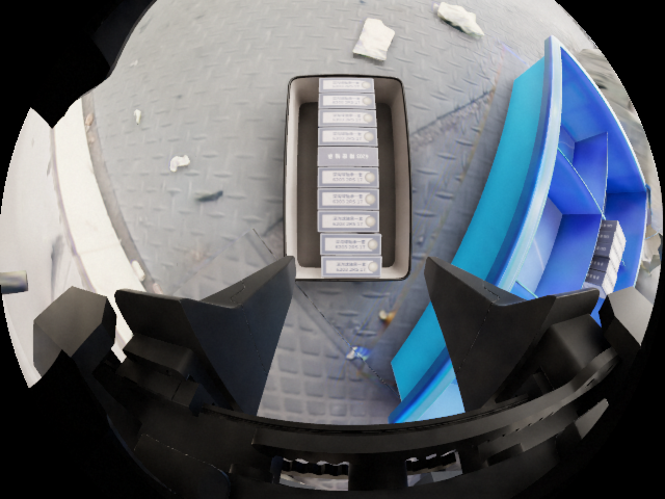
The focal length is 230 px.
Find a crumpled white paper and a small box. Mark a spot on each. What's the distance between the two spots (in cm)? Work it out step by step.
Crumpled white paper: pixel (449, 17), depth ~ 16.8 cm
Small box: pixel (341, 241), depth ~ 16.7 cm
Difference across the image ~ 34.6 cm
Depth difference = 16.8 - 16.7 = 0.1 cm
Distance = sqrt(difference across the image**2 + depth difference**2) = sqrt(34.6**2 + 0.1**2) = 34.6 cm
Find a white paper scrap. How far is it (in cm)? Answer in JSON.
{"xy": [378, 33], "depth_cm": 18.3}
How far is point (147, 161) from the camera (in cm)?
21.0
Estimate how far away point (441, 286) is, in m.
0.09
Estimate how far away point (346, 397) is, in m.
0.21
